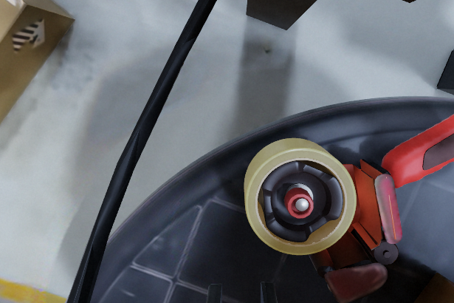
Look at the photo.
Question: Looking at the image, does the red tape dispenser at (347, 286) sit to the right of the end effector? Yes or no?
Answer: yes

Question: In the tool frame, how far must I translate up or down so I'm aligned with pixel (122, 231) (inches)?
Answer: 1.2 inches down

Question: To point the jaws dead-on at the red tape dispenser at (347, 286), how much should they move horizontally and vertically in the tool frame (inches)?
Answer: 3.7 inches right; 2.1 inches down

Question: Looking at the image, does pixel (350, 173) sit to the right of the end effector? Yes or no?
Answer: yes

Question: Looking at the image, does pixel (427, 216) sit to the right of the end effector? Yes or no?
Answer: yes

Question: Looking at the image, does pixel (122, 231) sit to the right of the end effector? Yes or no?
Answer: no

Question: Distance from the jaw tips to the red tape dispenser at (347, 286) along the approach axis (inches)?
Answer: approx. 4.5 inches

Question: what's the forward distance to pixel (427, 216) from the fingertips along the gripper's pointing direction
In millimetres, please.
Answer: approx. 177 millimetres

